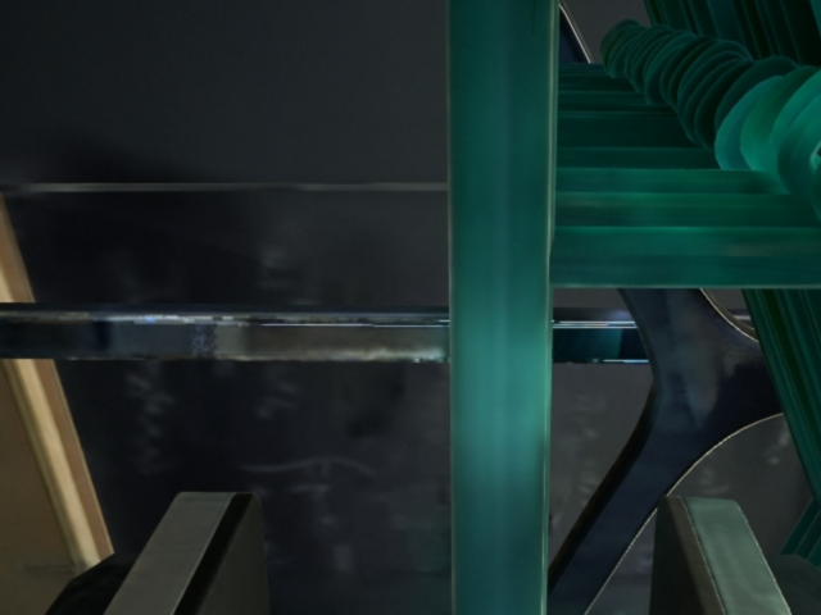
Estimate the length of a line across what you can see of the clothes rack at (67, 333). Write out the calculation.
Real size ≈ 3.0 cm
Edge pixels: (224, 361), (225, 305)
Apparent size = √((225 - 224)² + (361 - 305)²) = 56 px
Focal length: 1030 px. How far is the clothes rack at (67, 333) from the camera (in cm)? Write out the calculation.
Distance from the camera = focal length · real size / apparent size = 1030 · 3.0 / 56 = 55.2 cm
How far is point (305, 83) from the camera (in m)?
1.369
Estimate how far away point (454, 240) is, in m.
0.091
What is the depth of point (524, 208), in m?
0.088
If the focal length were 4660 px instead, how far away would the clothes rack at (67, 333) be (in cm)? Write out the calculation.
Distance from the camera = focal length · real size / apparent size = 4660 · 3.0 / 56 = 249.6 cm
